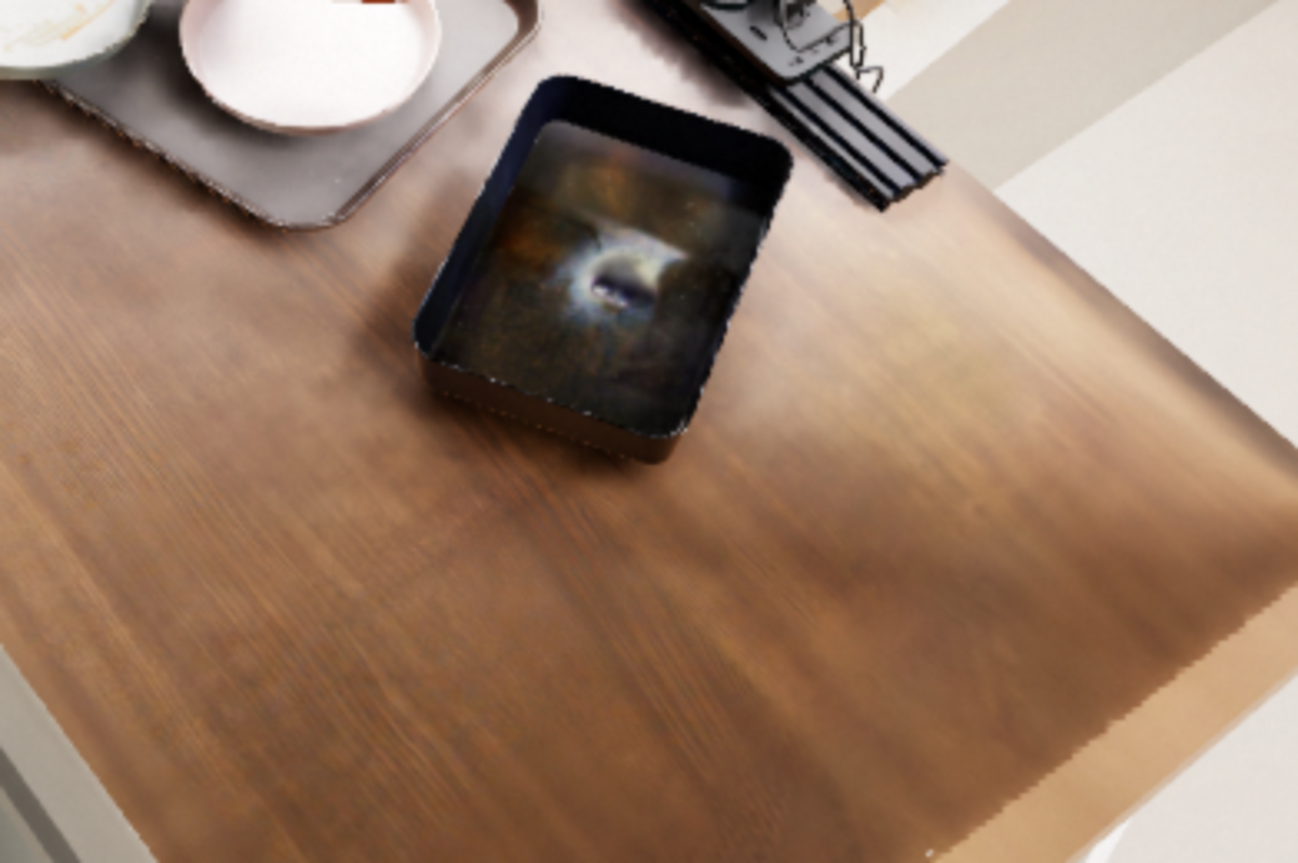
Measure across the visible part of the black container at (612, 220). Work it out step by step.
Real span ≈ 18.5 cm
Opposite edges: (471, 209), (733, 316)
Span in the image = √((733 - 471)² + (316 - 209)²) = 283 px
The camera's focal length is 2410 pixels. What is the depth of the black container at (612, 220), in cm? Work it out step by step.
Depth = focal length × real span / span in the image = 2410 × 18.5 / 283 = 157.5 cm
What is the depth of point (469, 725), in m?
1.390
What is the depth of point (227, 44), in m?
1.732
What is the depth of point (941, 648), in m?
1.426
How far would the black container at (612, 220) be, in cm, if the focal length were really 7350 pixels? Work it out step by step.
Depth = focal length × real span / span in the image = 7350 × 18.5 / 283 = 480.5 cm
